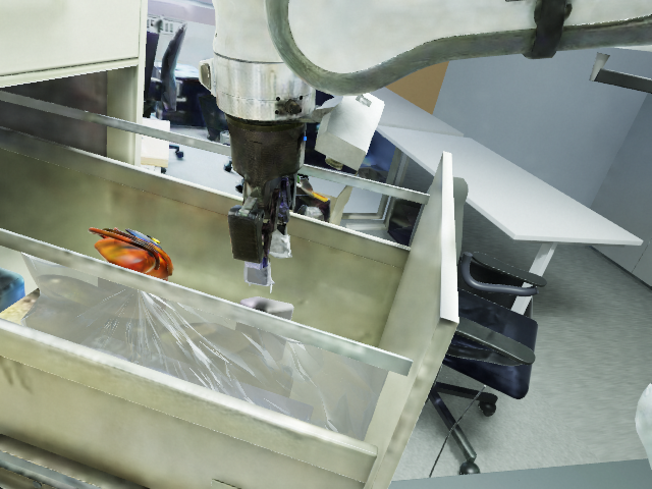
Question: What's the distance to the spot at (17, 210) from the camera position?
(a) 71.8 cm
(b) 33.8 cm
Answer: (a)

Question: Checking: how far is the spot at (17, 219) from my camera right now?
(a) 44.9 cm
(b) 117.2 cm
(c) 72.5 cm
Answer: (c)

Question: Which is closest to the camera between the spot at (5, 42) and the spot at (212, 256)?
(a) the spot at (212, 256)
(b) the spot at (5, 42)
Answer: (b)

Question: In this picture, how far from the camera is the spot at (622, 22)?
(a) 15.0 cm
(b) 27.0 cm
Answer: (b)

